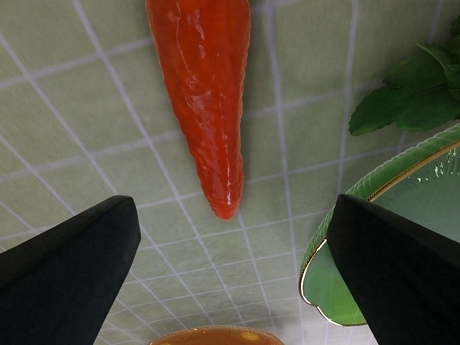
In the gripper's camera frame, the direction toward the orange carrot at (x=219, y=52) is up.
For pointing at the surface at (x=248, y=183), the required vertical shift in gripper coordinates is down.
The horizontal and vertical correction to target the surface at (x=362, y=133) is 70 millimeters to the right and 19 millimeters up.
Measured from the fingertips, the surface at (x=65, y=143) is 115 millimeters away.
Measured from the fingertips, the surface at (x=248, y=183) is 72 millimeters away.
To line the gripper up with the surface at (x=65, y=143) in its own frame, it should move 101 millimeters to the left and 12 millimeters up.
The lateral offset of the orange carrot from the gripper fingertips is 7 millimeters to the left.
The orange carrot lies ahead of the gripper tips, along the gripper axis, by 16 millimeters.
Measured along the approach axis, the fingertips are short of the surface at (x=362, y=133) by 49 millimeters.
